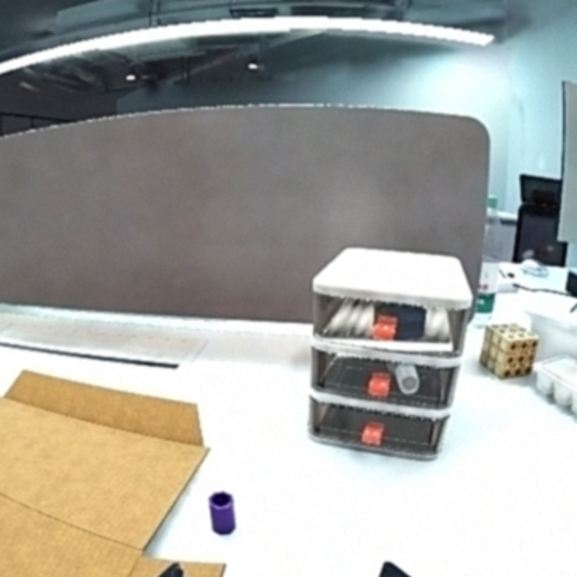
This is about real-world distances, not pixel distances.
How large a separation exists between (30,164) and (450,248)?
704mm

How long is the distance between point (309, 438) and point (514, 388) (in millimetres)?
283

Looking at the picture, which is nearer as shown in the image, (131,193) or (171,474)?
(171,474)

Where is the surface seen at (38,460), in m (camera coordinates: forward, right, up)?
(0.298, -0.221, -0.153)

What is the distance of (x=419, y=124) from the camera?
0.531m

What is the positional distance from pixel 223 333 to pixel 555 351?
495 millimetres

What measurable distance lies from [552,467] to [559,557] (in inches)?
4.57

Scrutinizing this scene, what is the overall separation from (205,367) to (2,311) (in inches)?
19.87

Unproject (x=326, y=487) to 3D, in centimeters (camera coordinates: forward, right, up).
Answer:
(31.3, 3.3, -16.4)

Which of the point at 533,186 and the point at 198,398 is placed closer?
the point at 198,398

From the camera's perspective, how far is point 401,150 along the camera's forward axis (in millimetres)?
543

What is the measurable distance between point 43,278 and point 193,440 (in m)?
0.487

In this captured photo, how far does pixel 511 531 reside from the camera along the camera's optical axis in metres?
0.249

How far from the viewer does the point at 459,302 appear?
0.299 meters

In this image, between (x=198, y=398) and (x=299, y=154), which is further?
(x=299, y=154)

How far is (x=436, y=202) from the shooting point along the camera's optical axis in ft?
1.827

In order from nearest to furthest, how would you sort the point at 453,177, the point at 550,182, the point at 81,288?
the point at 453,177 < the point at 81,288 < the point at 550,182

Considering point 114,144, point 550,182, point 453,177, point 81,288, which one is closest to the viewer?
point 453,177

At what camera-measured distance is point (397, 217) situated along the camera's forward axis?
1.867 ft

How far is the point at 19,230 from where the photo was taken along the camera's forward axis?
635 mm

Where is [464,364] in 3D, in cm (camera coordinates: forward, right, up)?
(53.5, 24.7, -10.5)

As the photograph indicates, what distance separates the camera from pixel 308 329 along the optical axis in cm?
65.8

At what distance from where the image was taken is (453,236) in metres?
0.566
